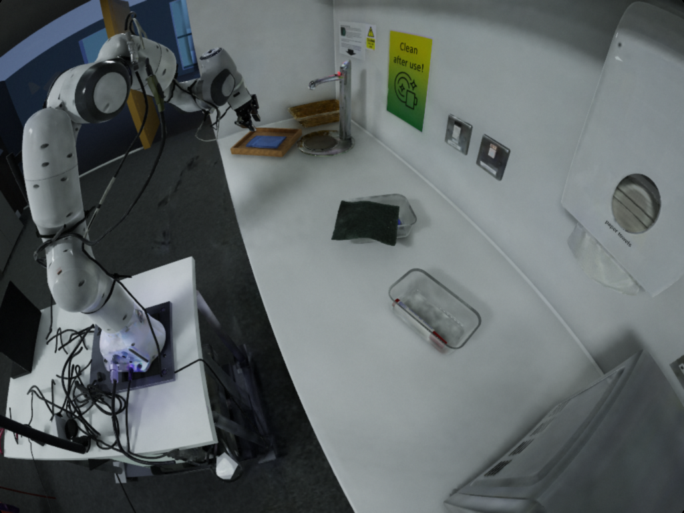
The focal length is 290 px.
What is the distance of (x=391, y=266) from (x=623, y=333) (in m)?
0.539

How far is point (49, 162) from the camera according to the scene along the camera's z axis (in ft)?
0.908

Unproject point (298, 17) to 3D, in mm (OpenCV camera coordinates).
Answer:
(-176, -961, 895)

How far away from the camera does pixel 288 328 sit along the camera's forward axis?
555 millimetres

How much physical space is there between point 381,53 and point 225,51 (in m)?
0.498

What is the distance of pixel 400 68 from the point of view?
0.758 m

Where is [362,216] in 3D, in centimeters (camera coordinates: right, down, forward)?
(4.7, -9.1, 66.5)

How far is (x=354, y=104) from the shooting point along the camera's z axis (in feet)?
3.668

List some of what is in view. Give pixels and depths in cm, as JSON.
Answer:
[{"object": "black panel", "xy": [23, 325], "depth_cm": 57.8}, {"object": "blue folded cloth", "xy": [272, 141], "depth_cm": 103.5}, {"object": "brown wicker basket", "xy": [330, 108], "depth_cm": 125.3}, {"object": "clear container", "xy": [432, 295], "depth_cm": 57.9}]

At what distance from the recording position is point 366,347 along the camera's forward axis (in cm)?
52.8

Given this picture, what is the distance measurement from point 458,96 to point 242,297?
4.985 ft

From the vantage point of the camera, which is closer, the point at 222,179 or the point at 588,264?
the point at 588,264

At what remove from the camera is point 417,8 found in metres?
0.568

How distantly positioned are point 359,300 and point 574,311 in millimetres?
484

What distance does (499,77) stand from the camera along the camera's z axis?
18.72 inches

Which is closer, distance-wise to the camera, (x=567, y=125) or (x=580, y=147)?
(x=580, y=147)

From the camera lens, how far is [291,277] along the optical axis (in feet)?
2.095

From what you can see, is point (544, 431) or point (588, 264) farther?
point (588, 264)
